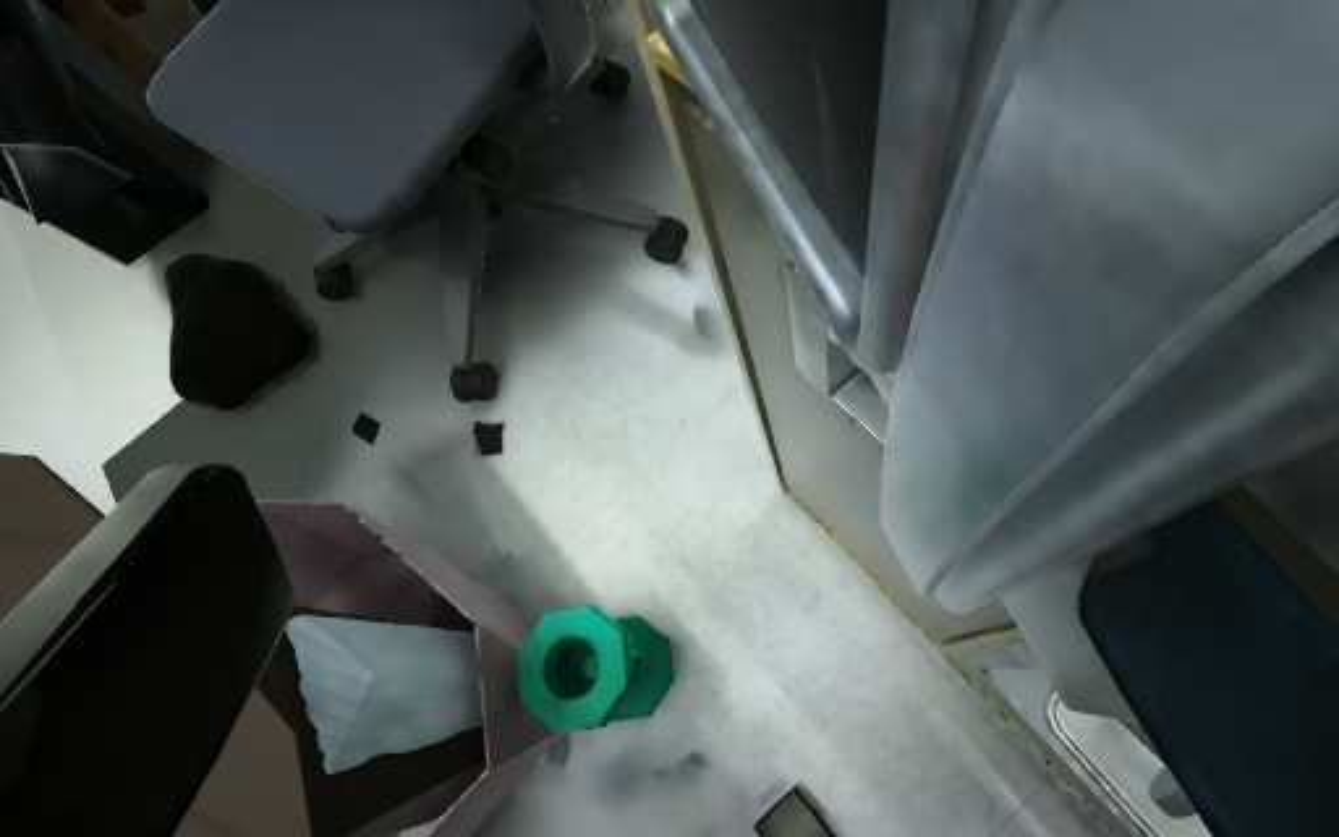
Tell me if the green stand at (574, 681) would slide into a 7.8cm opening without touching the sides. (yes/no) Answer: No.
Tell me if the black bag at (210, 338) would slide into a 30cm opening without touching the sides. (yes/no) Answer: Yes.
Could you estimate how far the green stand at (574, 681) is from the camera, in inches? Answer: 30.3
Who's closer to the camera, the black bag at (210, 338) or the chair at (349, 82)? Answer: chair
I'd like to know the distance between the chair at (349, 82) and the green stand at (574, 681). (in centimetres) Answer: 73.8
